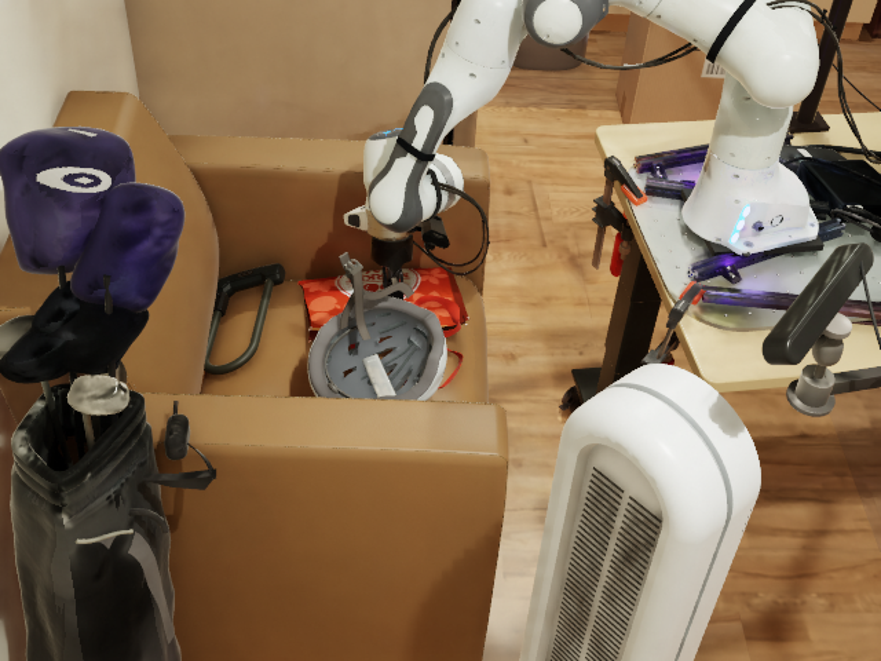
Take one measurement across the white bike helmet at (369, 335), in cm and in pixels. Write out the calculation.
True span ≈ 21.4 cm
Endpoints: (326, 322), (445, 360)
Span in the image = √((445 - 326)² + (360 - 322)²) = 125 px
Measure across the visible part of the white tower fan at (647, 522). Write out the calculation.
True span ≈ 22.5 cm
Endpoints: (548, 504), (740, 539)
Span in the image = √((740 - 548)² + (539 - 504)²) = 195 px
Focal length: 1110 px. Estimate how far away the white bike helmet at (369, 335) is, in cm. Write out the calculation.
Distance = focal length · true span / span in the image = 1110 · 21.4 / 125 = 190.0 cm
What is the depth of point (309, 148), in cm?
207.9
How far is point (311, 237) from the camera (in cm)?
214.4
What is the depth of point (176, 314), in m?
1.81
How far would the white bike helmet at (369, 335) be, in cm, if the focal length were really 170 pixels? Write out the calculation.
Distance = focal length · true span / span in the image = 170 · 21.4 / 125 = 29.1 cm
